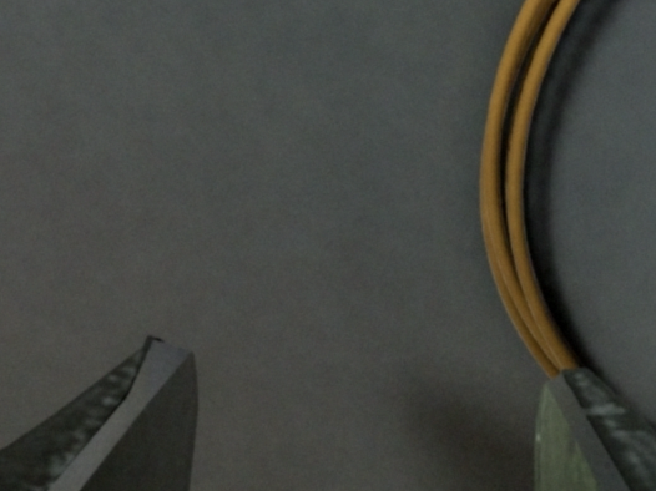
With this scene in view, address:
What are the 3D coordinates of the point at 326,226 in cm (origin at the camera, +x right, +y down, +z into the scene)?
(0.0, -0.3, 18.7)

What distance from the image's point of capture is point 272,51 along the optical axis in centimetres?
17.1

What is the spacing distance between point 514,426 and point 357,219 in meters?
0.043

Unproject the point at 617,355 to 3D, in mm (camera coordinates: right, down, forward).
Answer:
(41, 15, 196)

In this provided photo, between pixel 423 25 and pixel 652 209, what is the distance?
0.040 meters

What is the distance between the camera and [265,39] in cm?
17.0

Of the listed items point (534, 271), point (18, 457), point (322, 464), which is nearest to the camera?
point (18, 457)

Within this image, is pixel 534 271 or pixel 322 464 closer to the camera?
pixel 534 271

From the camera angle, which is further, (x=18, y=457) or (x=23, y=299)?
(x=23, y=299)

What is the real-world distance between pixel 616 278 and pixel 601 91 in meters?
0.030

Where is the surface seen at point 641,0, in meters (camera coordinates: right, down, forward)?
(0.036, -0.028, 0.161)

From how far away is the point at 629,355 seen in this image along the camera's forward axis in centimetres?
19.5

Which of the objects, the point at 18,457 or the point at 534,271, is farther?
the point at 534,271

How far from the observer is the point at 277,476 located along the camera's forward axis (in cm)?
22.0

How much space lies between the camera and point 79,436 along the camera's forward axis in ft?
0.369

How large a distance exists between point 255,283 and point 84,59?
41 mm

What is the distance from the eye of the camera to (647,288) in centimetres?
18.8

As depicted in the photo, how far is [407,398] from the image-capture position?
205mm

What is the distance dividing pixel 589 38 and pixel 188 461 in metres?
0.068

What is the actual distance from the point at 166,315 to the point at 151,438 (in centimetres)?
8.1

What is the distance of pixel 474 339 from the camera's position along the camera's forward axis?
197mm

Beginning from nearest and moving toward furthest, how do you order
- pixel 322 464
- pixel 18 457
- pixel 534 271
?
pixel 18 457 → pixel 534 271 → pixel 322 464

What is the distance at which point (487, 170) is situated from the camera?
0.564ft
